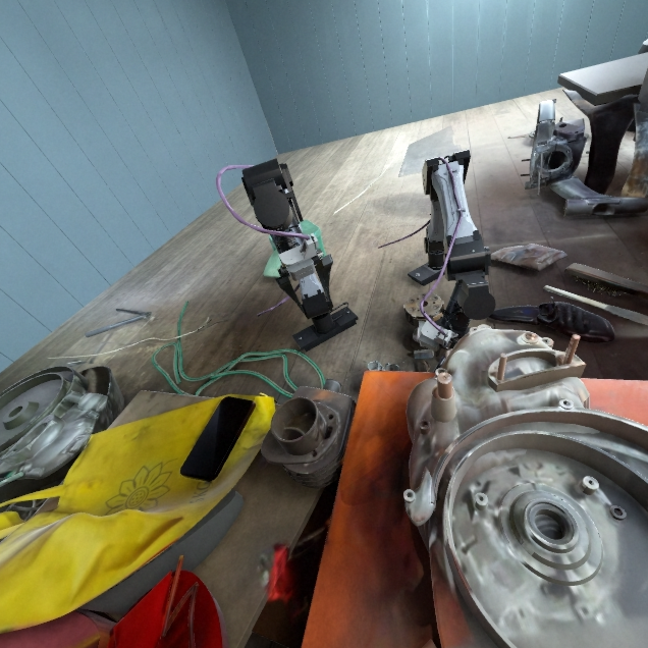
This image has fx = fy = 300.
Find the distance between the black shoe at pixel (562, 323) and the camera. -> approximately 713 mm
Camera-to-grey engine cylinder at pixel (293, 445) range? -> approximately 435 mm
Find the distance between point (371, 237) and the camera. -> approximately 1390 mm
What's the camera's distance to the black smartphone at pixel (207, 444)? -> approximately 603 mm
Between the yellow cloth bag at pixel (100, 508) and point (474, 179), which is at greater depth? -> point (474, 179)
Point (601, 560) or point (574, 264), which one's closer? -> point (601, 560)
